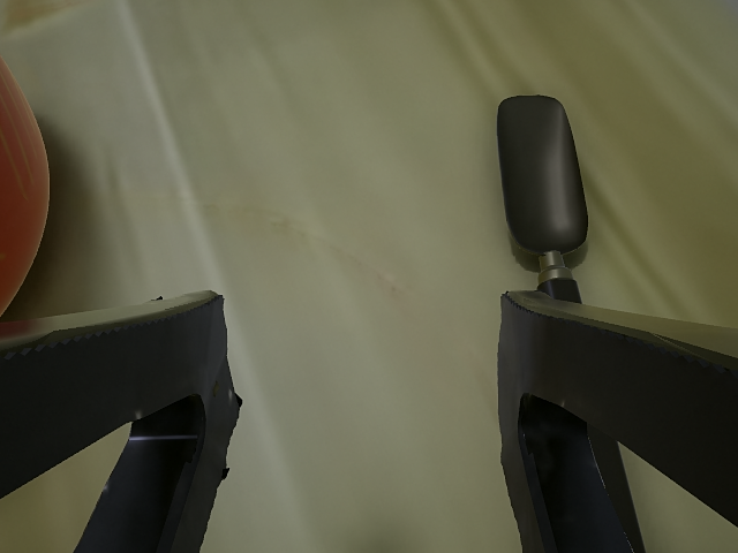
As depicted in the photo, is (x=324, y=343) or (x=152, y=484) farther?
(x=324, y=343)

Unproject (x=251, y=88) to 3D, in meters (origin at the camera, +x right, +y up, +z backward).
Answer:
(-0.037, 0.059, -0.185)

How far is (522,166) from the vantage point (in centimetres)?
16.0

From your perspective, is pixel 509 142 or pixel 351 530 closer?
pixel 351 530

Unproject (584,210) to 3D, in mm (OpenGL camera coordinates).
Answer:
(56, 17, -153)

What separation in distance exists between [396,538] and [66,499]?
76 mm

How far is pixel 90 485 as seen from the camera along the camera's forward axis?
137mm

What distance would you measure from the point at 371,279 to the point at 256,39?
95mm

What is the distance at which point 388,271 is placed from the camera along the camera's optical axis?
15.6cm

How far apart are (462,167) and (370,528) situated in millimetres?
99

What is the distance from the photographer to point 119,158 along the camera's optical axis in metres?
0.176

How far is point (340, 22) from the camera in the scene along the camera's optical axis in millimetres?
195

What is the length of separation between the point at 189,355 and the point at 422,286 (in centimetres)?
10.3

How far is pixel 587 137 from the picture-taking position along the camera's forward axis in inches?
6.77

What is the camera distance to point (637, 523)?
12.2cm

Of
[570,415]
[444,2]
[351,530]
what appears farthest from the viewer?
[444,2]

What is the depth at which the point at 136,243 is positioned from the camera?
0.163 metres
